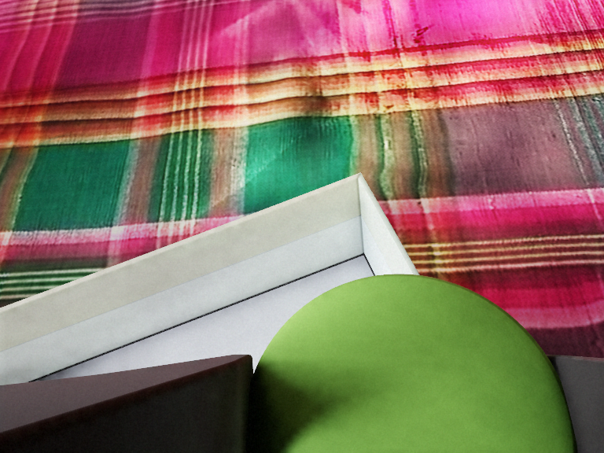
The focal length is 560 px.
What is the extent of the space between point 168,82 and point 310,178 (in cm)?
7.6

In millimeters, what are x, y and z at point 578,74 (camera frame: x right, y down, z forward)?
(94, -52, 190)

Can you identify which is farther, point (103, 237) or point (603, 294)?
point (103, 237)

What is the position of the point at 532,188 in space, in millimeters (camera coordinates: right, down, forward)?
(69, -11, 168)

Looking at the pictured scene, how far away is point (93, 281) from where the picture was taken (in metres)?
0.126

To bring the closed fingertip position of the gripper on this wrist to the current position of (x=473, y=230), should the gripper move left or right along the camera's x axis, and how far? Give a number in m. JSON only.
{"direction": "right", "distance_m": 0.039}

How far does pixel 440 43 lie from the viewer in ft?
0.681

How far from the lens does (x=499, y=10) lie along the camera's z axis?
0.699 ft

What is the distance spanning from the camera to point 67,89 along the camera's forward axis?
0.222m

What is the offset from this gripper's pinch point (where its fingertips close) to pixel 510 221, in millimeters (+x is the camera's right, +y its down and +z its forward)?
(49, -24, 92)

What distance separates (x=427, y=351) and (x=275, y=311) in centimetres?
9.5

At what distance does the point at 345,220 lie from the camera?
143 millimetres

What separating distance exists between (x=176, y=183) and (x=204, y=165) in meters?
0.011

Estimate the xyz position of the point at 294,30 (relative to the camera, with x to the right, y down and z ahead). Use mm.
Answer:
(-3, -78, 223)

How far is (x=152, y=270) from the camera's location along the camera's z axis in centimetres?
13.1

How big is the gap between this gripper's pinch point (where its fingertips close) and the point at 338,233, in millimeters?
79

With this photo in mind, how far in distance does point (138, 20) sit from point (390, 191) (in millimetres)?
141

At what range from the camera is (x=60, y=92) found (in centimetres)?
22.1

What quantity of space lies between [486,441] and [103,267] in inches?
5.58

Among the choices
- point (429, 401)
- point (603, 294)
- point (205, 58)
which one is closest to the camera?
point (429, 401)

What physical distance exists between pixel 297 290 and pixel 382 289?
0.090 m

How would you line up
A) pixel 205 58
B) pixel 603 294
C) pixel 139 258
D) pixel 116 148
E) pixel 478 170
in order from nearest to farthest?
pixel 139 258 < pixel 603 294 < pixel 478 170 < pixel 116 148 < pixel 205 58

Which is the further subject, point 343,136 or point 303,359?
point 343,136

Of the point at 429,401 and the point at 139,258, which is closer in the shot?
the point at 429,401

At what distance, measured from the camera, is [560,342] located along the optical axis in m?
0.141

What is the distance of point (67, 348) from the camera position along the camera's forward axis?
0.475 ft

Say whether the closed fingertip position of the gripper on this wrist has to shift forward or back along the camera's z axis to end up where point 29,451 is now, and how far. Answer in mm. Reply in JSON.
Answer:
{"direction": "back", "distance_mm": 54}
